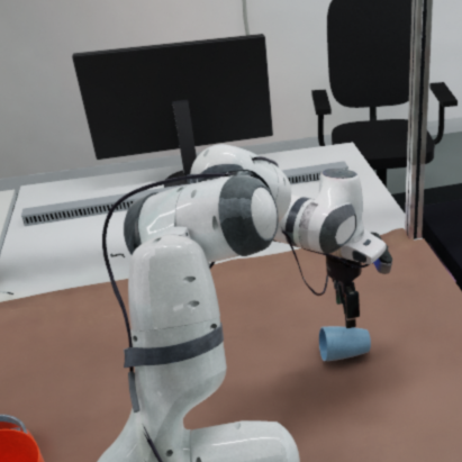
What's your best estimate of how long the blue cup is, in m? Return JSON.
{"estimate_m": 0.12}
Find the true width of the blue cup. (Unit: m) Return JSON.
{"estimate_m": 0.07}
So how far away from us is the blue cup in this picture, in m? Return JSON.
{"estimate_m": 1.50}
